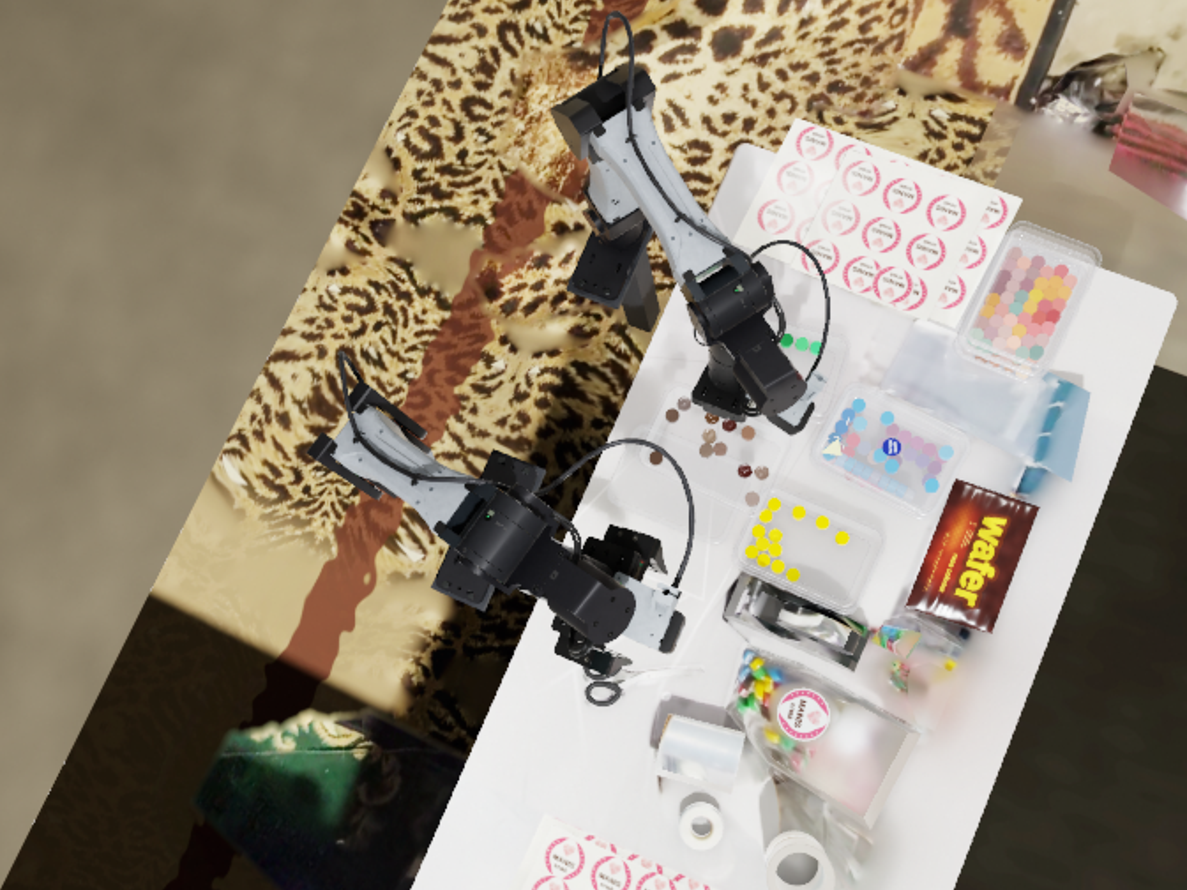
the clear plastic container located at x=1039, y=272 size along longest axis (feet) ... 0.6
true width of the clear plastic container located at x=1039, y=272 (feet) ... 0.4
the brown snack bag located at x=975, y=527 tip-to-tip length (feet) ... 0.6
the brown snack bag located at x=975, y=527 real width (feet) ... 0.4
true distance the clear plastic container located at x=1039, y=272 to the blue plastic packaging located at x=1064, y=440 (feet) ... 0.7
estimated depth of the black tape dispenser located at x=802, y=615 (feet) ... 4.5
